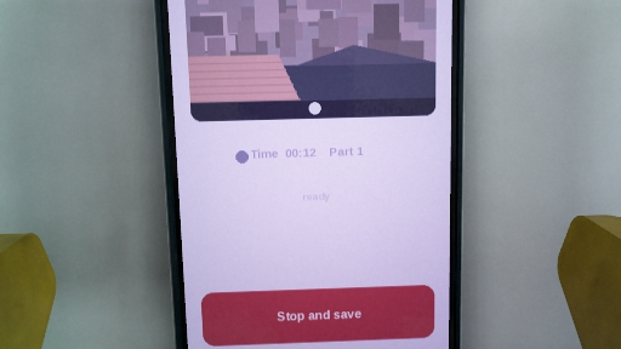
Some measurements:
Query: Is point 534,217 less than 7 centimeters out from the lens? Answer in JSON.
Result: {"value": false}
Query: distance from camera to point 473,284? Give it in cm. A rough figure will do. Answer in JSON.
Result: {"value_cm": 15}
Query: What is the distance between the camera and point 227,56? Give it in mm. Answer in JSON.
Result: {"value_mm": 131}
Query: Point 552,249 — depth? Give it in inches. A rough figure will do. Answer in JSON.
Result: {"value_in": 6}
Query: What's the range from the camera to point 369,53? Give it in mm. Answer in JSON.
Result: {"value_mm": 132}
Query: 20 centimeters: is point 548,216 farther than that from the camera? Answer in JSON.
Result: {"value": false}
